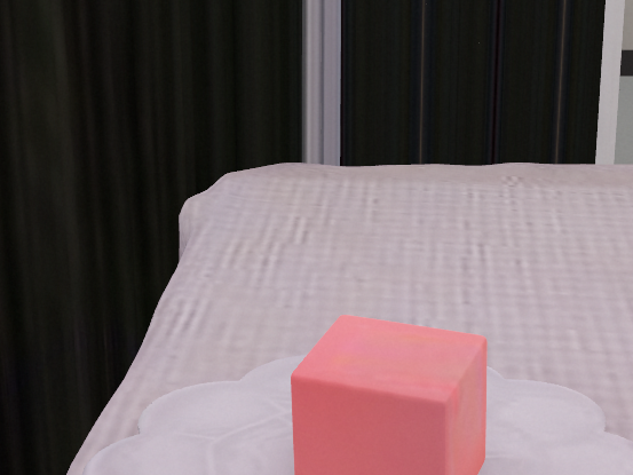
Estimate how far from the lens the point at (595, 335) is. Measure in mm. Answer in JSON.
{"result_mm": 577}

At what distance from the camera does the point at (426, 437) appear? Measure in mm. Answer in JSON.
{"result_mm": 394}

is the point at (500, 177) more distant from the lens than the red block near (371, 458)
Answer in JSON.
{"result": true}

